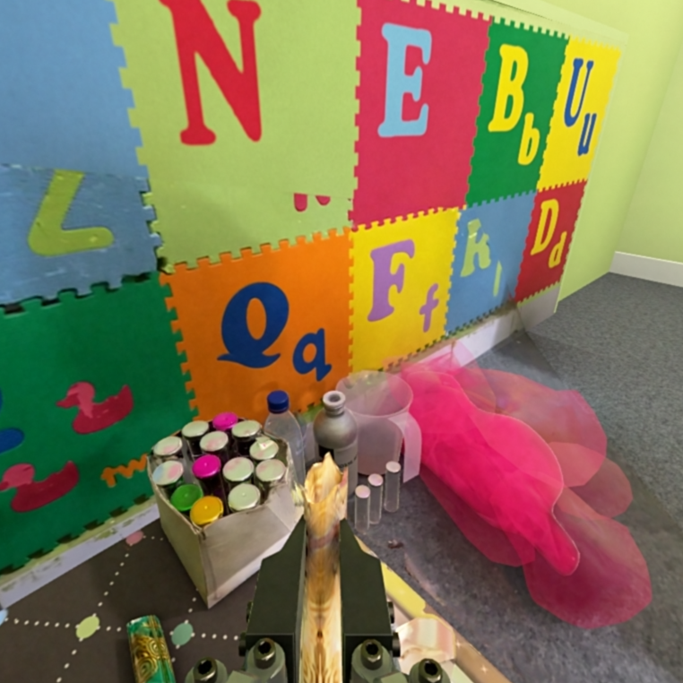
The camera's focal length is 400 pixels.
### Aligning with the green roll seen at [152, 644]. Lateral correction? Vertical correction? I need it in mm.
109 mm left, 137 mm down

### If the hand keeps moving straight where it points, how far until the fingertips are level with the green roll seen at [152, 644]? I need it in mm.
66 mm

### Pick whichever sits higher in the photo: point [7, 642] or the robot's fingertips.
the robot's fingertips

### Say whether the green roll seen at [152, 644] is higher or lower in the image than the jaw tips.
lower

